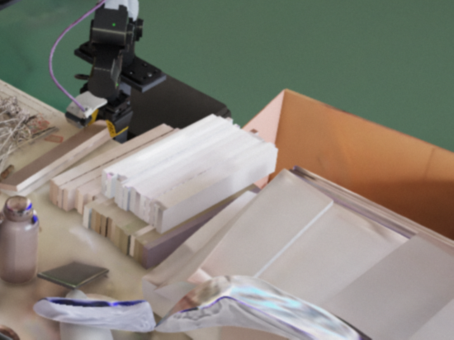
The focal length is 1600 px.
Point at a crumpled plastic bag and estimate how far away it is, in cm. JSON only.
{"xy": [79, 318], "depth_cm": 277.4}
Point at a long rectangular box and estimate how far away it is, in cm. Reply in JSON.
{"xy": [38, 168], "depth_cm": 320.9}
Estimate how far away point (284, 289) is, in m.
2.743
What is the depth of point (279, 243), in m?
2.838
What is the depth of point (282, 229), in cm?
287.5
